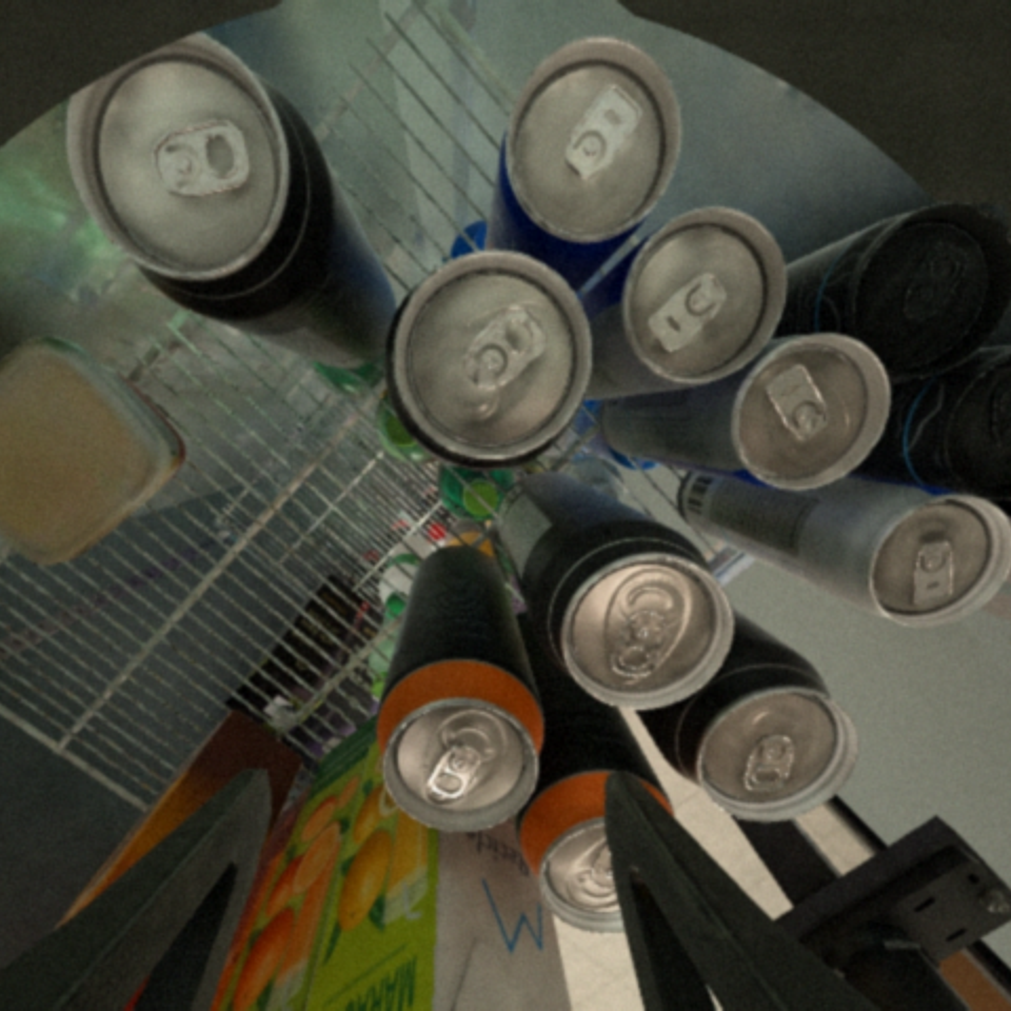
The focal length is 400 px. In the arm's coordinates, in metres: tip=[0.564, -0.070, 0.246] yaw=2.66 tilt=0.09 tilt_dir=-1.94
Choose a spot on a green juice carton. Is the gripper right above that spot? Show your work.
Green juice carton: pixel (274, 961)
Where the gripper would land: (451, 532)
Error right in the image: about -0.073 m
Error up in the image: about -0.165 m
Image right, in the arm's axes = (cos(yaw), sin(yaw)) = (cos(2.66), sin(2.66)) = (-0.886, 0.463)
Image up, in the arm's axes = (-sin(yaw), cos(yaw)) = (-0.463, -0.886)
Move = error right * image right + error up * image up = -0.073 * (-0.886, 0.463) + (-0.165) * (-0.463, -0.886) = (0.141, 0.112) m
Goal = tip + move = (0.564, -0.070) + (0.141, 0.112) = (0.705, 0.042) m
Distance to move = sqrt(0.141^2 + 0.112^2) = 0.180 m
Lined up (within 0.02 m)? 0.180 >= 0.02, so no
